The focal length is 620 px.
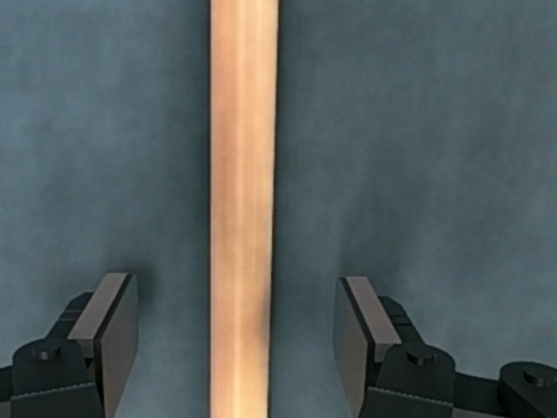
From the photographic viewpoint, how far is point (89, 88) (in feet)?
0.486

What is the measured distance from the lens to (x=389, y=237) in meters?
0.163

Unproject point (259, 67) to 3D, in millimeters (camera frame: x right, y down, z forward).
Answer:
(-4, -31, 135)

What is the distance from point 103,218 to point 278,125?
0.051 m

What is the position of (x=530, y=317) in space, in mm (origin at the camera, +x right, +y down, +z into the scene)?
(67, 29, 171)

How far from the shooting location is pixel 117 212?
157 mm

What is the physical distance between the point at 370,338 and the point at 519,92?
75mm

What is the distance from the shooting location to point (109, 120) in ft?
0.494

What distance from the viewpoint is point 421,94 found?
0.153 m

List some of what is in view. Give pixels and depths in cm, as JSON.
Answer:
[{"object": "drumstick", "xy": [243, 58], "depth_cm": 13.3}]

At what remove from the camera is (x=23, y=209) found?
156mm

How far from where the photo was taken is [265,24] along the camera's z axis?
0.133m

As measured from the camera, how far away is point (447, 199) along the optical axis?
160 mm

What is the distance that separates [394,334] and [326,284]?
4.4cm
